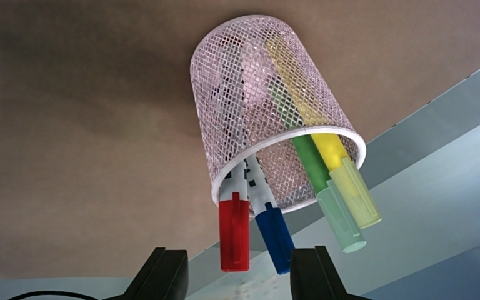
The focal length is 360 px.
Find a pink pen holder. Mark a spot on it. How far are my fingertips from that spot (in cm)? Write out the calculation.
Where the fingertips would meet: at (240, 262), depth: about 17.0 cm
Pink pen holder: at (253, 76), depth: about 26.1 cm
Ahead = object depth - fingertip depth = 26.1 - 17.0 = 9.1 cm
Right of the fingertips: about 1.0 cm
Down from the fingertips: about -10.7 cm
Total distance = sqrt(ahead^2 + right^2 + down^2) = sqrt(9.1^2 + 1.0^2 + (-10.7)^2) = 14.1 cm
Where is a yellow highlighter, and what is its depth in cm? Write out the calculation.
Location: (350, 187)
Opposite edges: (334, 183), (358, 171)
Span in the image = sqrt((358 - 334)^2 + (183 - 171)^2) = 27 px
Actual span: about 1.5 cm
Distance from the camera = focal length * actual span / span in the image = 360 * 1.5 / 27 = 20.0 cm
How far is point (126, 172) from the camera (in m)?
0.321
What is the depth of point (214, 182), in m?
0.182
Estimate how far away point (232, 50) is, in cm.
21.8
